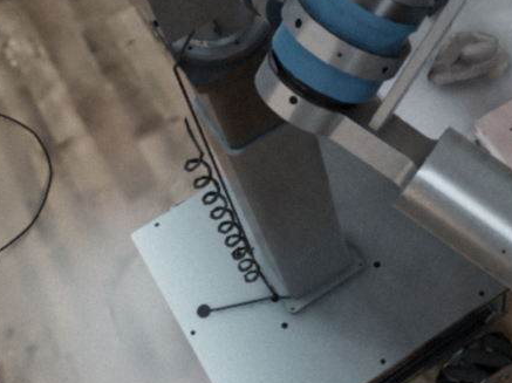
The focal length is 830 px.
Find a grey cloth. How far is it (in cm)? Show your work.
Pixel: (470, 59)
Opposite edges: (434, 59), (505, 51)
Size in pixels = √((505 − 434)² + (59 − 51)²) = 71 px
Real size ≈ 11.9 cm
Distance from the camera = focal length × real size / size in pixels = 830 × 11.9 / 71 = 139.1 cm
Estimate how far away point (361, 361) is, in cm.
156.0
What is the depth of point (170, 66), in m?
2.48
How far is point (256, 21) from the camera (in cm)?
105.7
